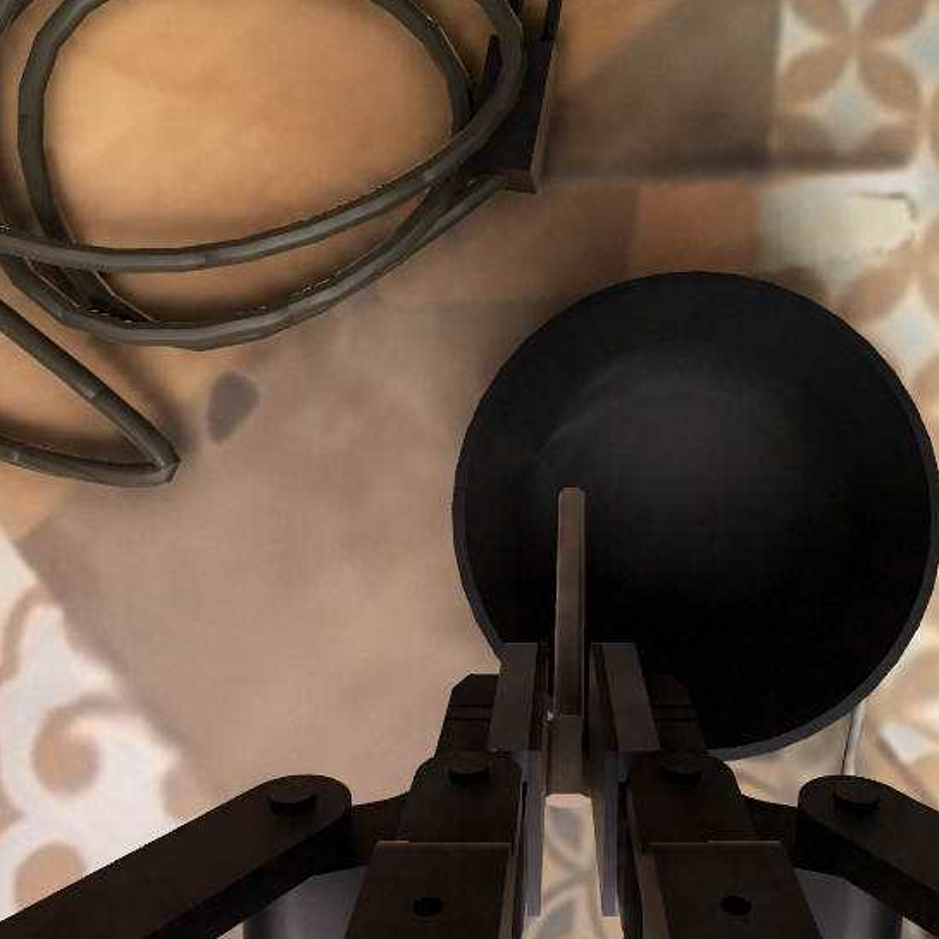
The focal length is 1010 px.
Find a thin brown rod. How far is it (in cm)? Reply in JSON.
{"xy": [559, 789], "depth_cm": 15.2}
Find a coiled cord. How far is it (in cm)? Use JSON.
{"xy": [498, 152], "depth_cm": 24.5}
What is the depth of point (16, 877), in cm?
24.8
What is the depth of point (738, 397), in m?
0.247
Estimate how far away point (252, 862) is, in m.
0.096
